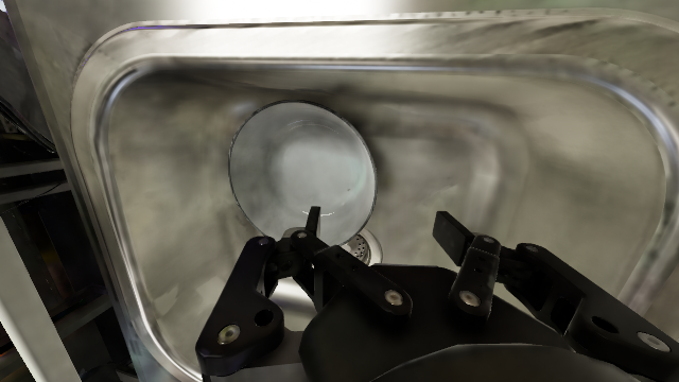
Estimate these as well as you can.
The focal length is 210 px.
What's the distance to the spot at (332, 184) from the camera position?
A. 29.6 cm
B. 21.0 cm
A
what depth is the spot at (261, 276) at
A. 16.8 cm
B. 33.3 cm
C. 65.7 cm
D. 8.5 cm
D
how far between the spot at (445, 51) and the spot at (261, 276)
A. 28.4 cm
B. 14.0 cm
B
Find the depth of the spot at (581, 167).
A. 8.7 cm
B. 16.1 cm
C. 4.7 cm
B
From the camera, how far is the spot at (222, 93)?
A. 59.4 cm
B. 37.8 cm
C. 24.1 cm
C
